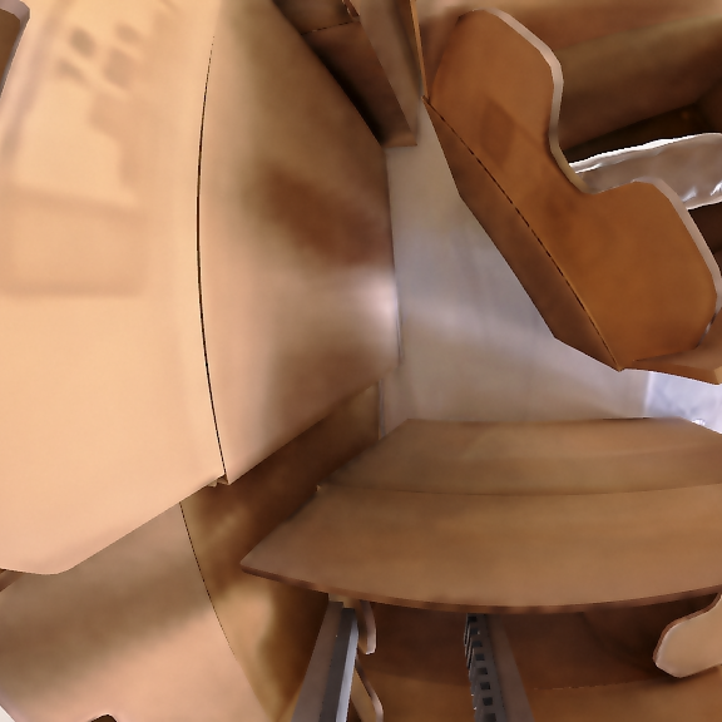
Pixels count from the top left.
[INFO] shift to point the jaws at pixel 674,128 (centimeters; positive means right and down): [16.0, -19.1]
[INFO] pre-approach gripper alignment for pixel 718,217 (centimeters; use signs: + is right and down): [18.4, -13.6]
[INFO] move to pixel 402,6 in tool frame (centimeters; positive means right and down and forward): [-0.5, -24.1, 10.1]
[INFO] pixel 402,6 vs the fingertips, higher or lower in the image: higher
